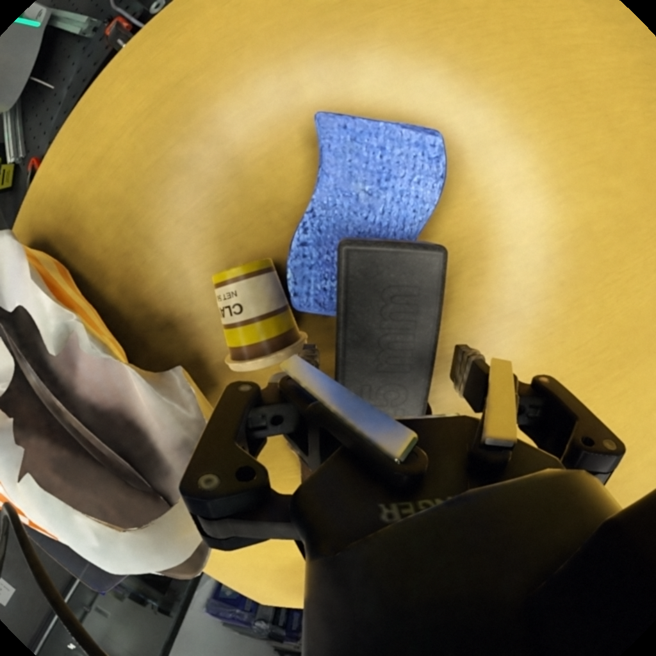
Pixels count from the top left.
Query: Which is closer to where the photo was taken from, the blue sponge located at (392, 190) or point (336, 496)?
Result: point (336, 496)
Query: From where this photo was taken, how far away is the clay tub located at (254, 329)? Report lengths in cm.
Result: about 15.6 cm
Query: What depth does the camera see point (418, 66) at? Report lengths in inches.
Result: about 4.8 in
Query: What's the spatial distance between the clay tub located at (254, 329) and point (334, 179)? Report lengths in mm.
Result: about 87 mm
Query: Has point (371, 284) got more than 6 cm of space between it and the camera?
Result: yes
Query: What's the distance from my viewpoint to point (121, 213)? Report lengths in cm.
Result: about 18.3 cm
